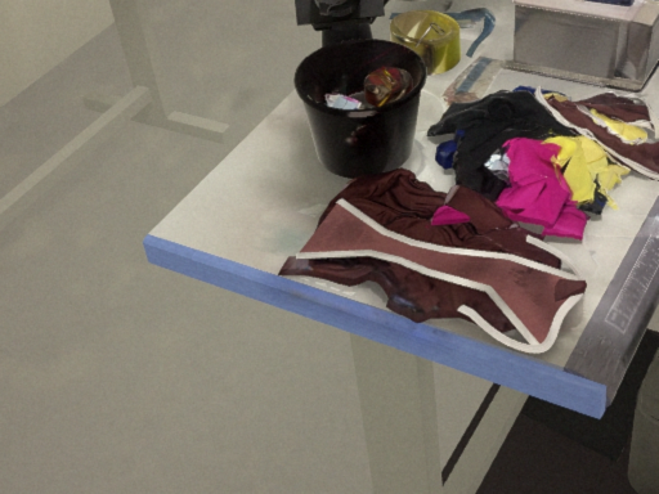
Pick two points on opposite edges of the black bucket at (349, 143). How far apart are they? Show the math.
Actual size ≈ 13.7 cm
Edge pixels: (307, 120), (420, 92)
Size in pixels = √((420 - 307)² + (120 - 92)²) = 116 px
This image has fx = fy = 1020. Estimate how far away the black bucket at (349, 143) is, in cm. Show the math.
Depth = focal length · actual size / size in pixels = 1020 · 13.7 / 116 = 120.5 cm
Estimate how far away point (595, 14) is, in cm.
124.6
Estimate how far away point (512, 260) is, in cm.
103.5
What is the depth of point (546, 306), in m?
1.01
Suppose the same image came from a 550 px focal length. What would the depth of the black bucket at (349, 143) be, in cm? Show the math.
Depth = focal length · actual size / size in pixels = 550 · 13.7 / 116 = 65.0 cm
